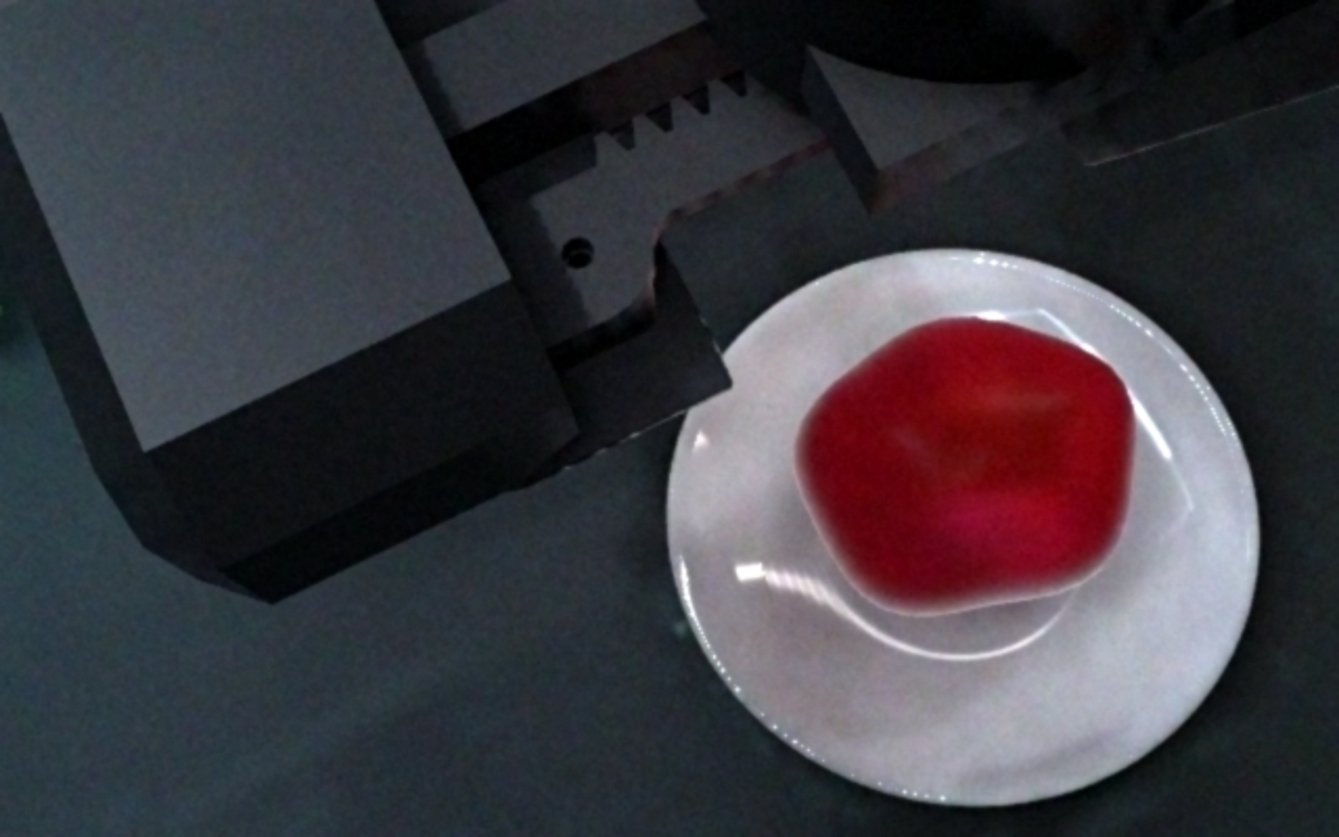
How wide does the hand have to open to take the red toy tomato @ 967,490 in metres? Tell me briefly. Looks like 0.053 meters.
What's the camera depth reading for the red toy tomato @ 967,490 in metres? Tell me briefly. Approximately 0.262 meters.
